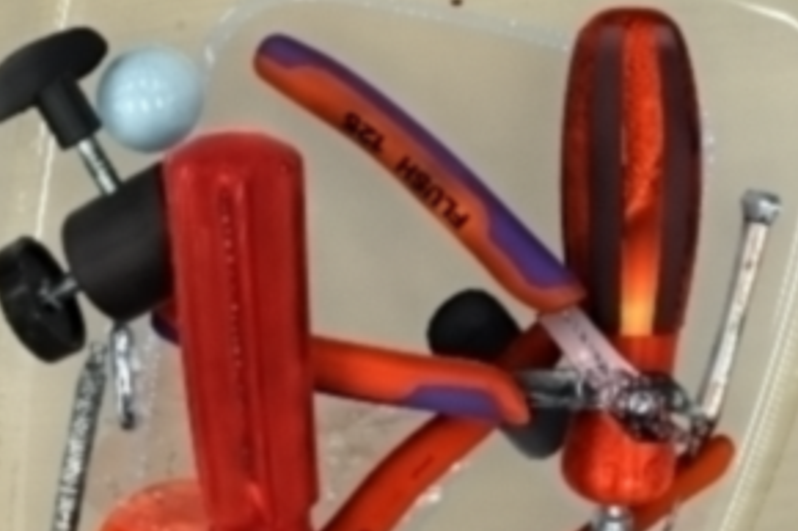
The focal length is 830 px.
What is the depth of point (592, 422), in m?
0.178
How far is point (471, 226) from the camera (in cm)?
17.0
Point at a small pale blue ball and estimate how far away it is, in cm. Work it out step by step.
Position in the image: (136, 97)
Endpoints: (149, 44), (149, 154)
Size in the image = 154 - 44 = 110 px
Physical size ≈ 2.4 cm
Distance from the camera = focal length * physical size / size in the image = 830 * 2.4 / 110 = 18.1 cm
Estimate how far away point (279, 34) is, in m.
0.181
